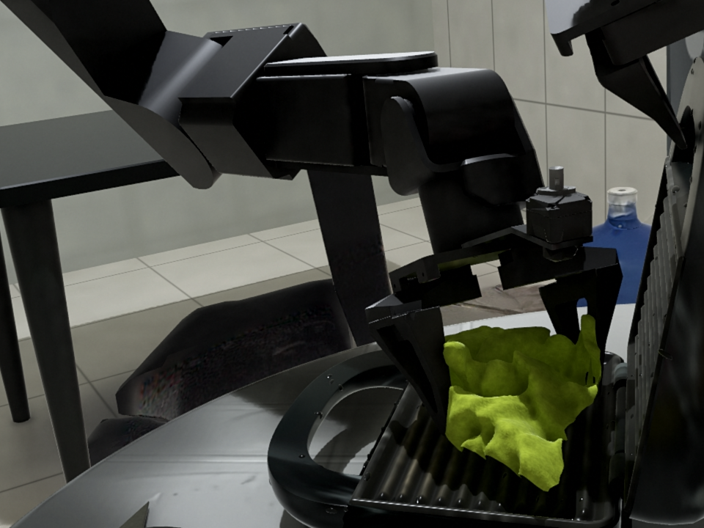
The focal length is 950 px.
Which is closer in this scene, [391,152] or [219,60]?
[391,152]

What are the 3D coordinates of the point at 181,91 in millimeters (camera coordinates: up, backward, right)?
(141, -775, -139)

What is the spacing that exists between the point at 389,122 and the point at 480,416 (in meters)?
0.186

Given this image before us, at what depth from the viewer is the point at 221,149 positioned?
746 millimetres

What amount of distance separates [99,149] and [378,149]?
4.470ft

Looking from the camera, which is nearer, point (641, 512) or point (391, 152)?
point (641, 512)

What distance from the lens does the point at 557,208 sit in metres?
0.473

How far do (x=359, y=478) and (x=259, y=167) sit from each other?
0.295 m

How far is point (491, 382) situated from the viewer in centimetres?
53.1

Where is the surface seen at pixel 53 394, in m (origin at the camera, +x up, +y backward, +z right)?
(-0.244, -1.766, -0.556)

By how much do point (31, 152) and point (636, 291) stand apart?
127.9 centimetres

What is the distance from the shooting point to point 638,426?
1.662 feet

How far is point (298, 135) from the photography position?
0.680 metres

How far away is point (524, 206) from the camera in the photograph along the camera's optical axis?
583 mm

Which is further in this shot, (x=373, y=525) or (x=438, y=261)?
(x=438, y=261)

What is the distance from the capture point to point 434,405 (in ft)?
1.811

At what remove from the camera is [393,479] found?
1.705ft
